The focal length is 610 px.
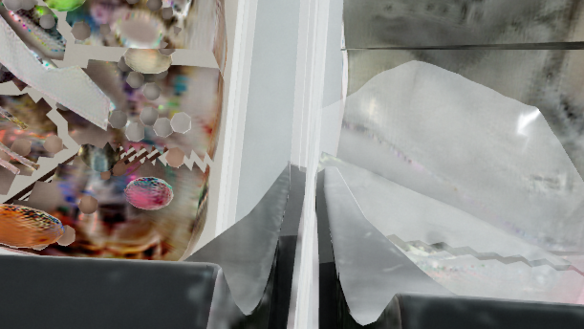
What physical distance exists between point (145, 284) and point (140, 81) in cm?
16.0

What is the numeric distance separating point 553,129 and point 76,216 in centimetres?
13.3

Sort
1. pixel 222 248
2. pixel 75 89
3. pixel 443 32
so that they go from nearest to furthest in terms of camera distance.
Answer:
pixel 222 248
pixel 443 32
pixel 75 89

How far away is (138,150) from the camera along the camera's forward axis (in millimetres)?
179

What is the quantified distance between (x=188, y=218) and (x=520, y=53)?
4.03 inches

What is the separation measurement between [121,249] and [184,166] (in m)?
0.031

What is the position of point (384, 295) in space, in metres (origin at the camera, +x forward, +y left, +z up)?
(0.074, -0.011, -0.016)

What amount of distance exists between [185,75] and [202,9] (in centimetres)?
2.1

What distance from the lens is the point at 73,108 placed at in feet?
0.564

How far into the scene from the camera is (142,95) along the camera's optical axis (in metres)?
0.186

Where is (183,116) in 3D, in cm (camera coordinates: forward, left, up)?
(16.6, 3.0, 1.3)

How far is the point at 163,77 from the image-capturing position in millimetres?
186

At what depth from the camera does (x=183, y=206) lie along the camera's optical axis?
0.183 metres

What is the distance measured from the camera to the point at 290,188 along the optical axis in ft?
0.408

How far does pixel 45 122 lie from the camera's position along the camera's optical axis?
0.187 metres

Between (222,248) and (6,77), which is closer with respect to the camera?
(222,248)

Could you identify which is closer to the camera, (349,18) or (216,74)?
(349,18)

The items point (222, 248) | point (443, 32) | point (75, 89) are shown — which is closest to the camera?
point (222, 248)

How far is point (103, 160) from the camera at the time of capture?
0.618 feet

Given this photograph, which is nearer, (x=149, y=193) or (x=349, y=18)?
(x=349, y=18)

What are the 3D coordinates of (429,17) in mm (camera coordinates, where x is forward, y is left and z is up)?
(142, -32, 34)

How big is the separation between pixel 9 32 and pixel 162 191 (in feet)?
0.206

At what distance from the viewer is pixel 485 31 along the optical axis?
0.141m
